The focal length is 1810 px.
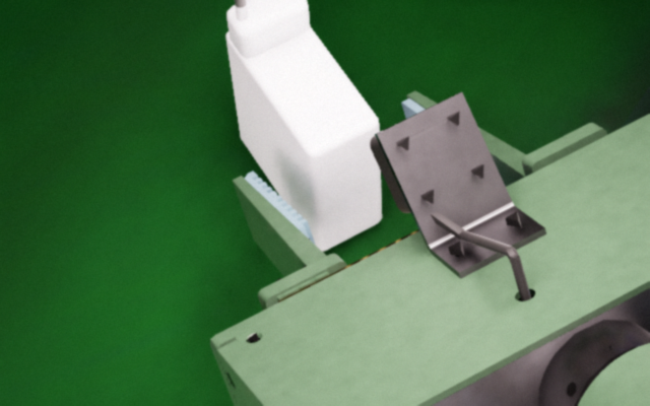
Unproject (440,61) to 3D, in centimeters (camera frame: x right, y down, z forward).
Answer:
(4.2, -5.2, 66.2)

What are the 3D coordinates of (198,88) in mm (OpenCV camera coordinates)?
(-46, -42, 660)

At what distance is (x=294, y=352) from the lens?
47.0cm

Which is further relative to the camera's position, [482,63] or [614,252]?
[482,63]

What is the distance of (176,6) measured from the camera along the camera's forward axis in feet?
2.235

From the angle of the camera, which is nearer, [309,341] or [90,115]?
[309,341]

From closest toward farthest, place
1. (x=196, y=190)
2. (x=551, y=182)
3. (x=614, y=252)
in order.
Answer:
(x=614, y=252)
(x=551, y=182)
(x=196, y=190)

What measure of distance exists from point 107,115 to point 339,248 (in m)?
0.102

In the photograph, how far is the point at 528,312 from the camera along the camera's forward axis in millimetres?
455

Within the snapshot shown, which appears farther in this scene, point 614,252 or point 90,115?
point 90,115

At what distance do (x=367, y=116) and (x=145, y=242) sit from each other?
3.98 inches

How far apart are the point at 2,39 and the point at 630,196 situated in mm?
284

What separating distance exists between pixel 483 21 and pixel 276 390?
9.95 inches

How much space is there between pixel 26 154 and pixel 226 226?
0.080m

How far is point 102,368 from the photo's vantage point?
0.601 metres

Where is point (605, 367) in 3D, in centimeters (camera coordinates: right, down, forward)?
(6.7, 3.9, 42.8)

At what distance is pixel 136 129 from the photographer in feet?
2.139

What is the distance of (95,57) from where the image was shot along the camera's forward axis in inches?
26.38

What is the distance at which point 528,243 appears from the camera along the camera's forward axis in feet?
1.580

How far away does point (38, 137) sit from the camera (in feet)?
2.139

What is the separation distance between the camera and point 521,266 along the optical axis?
1.498ft

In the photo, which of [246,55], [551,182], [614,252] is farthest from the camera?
[246,55]

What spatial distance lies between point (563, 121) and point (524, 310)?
20.1 cm
